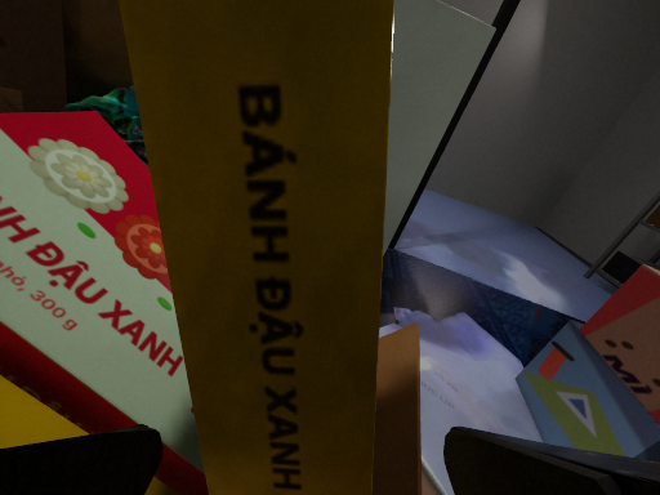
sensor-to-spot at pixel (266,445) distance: 8.9 cm
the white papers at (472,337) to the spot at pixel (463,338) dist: 5.3 cm
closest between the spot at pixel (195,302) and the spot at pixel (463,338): The spot at pixel (195,302)
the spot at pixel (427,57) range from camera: 70.6 cm
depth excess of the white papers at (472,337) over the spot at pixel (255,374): 107.9 cm
